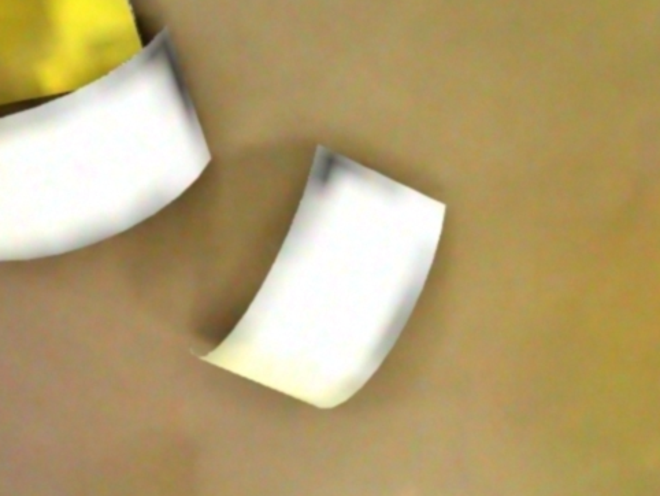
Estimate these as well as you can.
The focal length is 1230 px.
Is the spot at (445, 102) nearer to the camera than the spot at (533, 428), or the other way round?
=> the spot at (445, 102)
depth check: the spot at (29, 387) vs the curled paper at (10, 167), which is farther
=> the spot at (29, 387)
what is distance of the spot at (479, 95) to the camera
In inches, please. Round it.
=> ~6 in
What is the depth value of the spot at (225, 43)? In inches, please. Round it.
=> ~6 in
